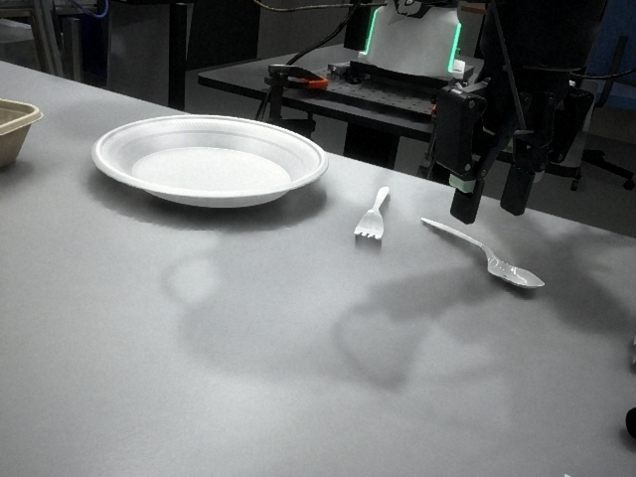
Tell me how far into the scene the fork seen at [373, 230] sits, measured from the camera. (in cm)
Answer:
52.1
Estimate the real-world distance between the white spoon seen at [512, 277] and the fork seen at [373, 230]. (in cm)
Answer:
12.2
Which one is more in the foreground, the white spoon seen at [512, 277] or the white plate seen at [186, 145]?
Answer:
white spoon
